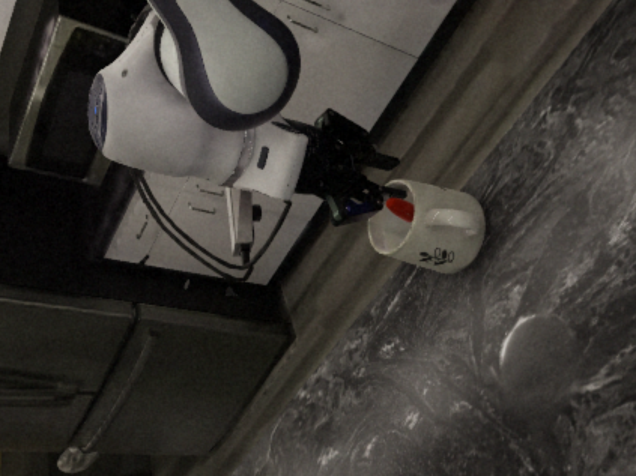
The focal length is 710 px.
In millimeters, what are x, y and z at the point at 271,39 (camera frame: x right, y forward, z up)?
(-36, 552, 154)

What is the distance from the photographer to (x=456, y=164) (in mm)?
2358

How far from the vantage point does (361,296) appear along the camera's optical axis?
2667mm

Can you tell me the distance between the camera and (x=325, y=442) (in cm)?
101.3

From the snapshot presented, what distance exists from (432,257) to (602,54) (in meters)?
0.278

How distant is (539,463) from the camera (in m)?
0.702

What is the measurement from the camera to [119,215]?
2.598 m

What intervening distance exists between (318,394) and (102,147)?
553 millimetres

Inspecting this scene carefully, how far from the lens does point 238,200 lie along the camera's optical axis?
0.761 metres

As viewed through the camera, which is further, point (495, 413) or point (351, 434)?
point (351, 434)

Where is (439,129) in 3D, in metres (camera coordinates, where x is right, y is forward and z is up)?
(0.424, 2.466, 0.377)

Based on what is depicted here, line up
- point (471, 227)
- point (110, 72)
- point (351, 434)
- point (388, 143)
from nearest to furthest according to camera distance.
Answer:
point (110, 72), point (471, 227), point (351, 434), point (388, 143)

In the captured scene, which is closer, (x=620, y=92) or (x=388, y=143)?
(x=620, y=92)

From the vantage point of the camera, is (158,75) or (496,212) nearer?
(158,75)

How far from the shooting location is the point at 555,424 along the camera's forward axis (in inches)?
27.32

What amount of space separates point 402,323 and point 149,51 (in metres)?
0.478

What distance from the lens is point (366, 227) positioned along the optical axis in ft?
8.950

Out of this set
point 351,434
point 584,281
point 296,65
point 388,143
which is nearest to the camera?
point 296,65

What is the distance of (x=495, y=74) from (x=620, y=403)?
5.909 feet

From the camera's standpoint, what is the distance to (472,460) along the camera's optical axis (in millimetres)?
775

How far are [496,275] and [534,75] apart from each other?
1511 mm

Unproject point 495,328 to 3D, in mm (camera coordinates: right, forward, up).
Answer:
(196, 783, -100)

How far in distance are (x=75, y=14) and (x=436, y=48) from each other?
4.013ft
